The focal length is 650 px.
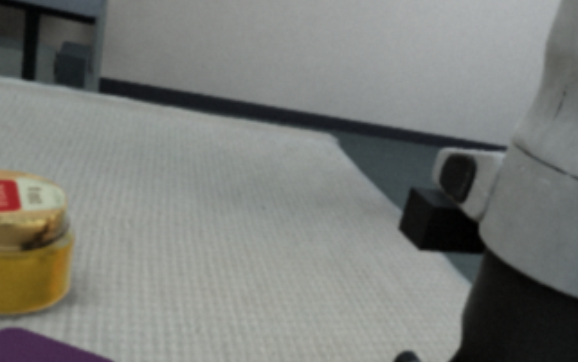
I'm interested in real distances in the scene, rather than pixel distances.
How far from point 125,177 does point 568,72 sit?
1.925ft

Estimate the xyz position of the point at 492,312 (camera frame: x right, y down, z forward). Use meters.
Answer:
(0.090, 0.058, 0.275)

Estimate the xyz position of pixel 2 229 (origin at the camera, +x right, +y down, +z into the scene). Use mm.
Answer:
(-177, 32, 442)

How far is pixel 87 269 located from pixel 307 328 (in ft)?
0.596

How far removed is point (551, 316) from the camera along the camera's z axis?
256 millimetres

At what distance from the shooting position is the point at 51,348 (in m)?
0.313

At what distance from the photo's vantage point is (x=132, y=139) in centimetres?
88.8

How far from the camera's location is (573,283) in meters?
0.243

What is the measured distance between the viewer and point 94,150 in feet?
2.681

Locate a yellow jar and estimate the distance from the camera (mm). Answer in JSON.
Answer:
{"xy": [53, 272], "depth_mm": 470}

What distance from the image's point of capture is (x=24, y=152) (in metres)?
0.763

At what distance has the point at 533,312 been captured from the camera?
26.0 centimetres

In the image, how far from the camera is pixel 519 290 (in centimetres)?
26.3
